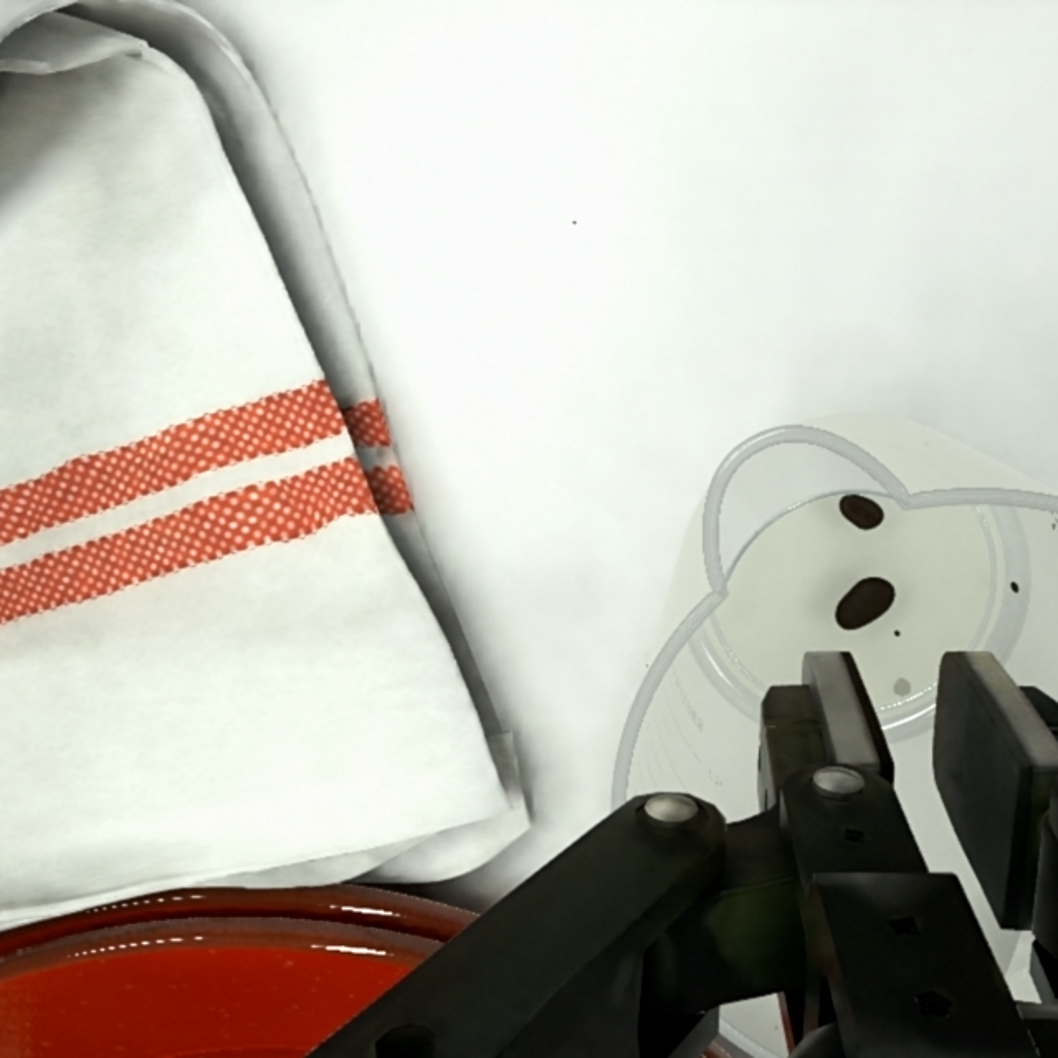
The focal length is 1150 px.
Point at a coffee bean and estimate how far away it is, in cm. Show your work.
Position in the image: (855, 607)
Opposite edges: (841, 627), (887, 581)
Apparent size = √((887 − 841)² + (627 − 581)²) = 65 px
True size ≈ 1.2 cm
Distance from the camera = focal length × true size ÷ apparent size = 1150 × 1.2 ÷ 65 = 21.2 cm
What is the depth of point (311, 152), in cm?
19.9
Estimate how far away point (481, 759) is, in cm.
21.3
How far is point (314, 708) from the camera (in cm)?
21.1
